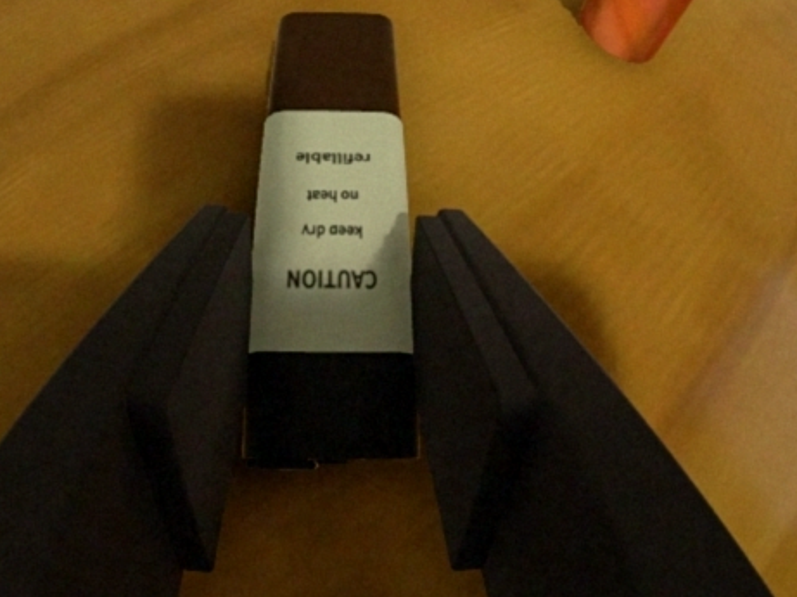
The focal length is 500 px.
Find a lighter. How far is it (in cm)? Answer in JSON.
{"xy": [362, 407], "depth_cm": 6.5}
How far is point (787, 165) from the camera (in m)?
0.113
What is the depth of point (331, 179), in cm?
7.7
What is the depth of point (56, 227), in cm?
9.0
